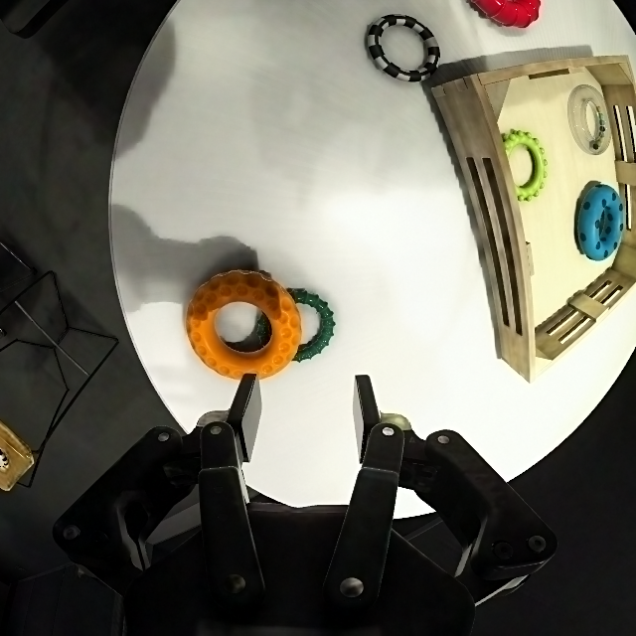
<question>What's the range from the camera to the green donut toy at pixel (534, 147)?</question>
<answer>around 221 mm</answer>
<question>Can you tell how far the dark green ring at pixel (321, 309) is from the camera?</question>
<answer>around 249 mm</answer>
<question>Estimate how far from the lens the chair at pixel (19, 464) is.</question>
<answer>around 633 mm</answer>
<question>Let me know the depth of the clear donut toy at pixel (576, 123).</question>
<answer>around 210 mm</answer>
<question>Compute the depth of the blue donut toy at pixel (595, 203) in camera coordinates.</question>
<answer>around 246 mm</answer>
